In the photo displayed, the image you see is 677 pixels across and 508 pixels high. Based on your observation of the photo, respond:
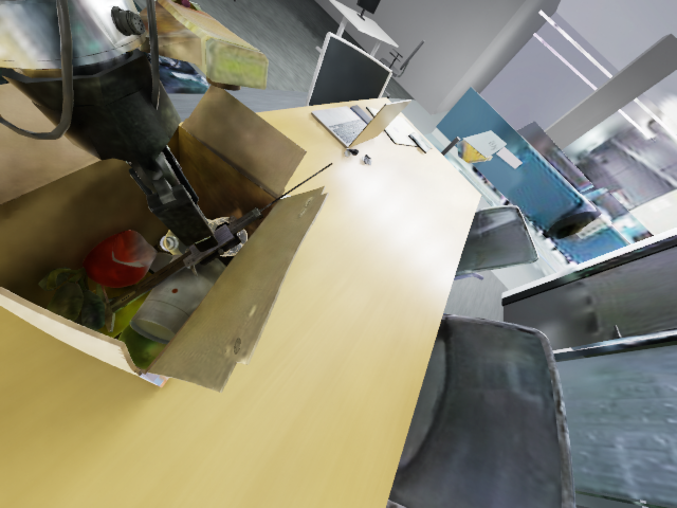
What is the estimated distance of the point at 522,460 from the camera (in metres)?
0.424

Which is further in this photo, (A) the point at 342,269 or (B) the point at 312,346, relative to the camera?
(A) the point at 342,269

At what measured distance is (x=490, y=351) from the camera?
2.007 feet

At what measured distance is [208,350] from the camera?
17.4 cm

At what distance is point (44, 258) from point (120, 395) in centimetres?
20.3

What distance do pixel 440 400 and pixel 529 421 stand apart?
6.76 inches

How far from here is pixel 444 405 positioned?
22.06 inches

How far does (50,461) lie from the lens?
0.879 feet

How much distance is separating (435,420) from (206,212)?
0.659m

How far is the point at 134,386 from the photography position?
33.1 centimetres

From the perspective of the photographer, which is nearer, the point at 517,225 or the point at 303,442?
the point at 303,442

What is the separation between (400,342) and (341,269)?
243 mm

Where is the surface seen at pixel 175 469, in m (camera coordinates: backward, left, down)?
(-0.310, 0.217, 0.286)

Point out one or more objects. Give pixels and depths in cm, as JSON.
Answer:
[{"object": "open laptop", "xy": [355, 134], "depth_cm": 105.9}, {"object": "grey metal caliper", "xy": [225, 243], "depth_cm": 31.1}, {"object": "red rounded toy", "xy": [131, 265], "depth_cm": 30.4}]

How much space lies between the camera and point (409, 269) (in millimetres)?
777

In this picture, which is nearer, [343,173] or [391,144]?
[343,173]

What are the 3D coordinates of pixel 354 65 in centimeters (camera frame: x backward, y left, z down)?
(-140.0, -9.8, -113.3)

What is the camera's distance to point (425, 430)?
1.738 ft
